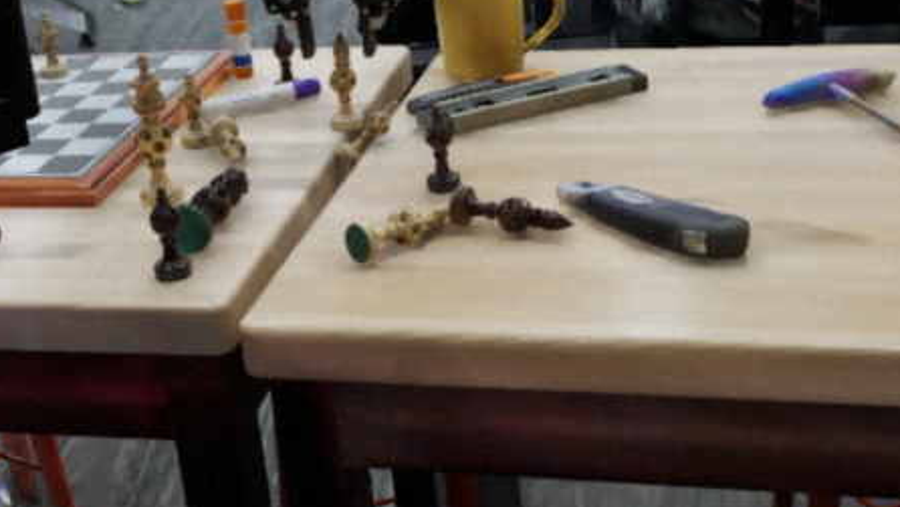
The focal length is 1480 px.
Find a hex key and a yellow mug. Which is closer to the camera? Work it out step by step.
Hex key: pixel (794, 93), depth ≈ 126.2 cm
Yellow mug: pixel (493, 33), depth ≈ 140.1 cm
Depths: 126.2 < 140.1
Closer to the camera: hex key
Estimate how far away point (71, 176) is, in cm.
123.6
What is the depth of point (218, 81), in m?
1.486
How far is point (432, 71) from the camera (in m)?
1.468
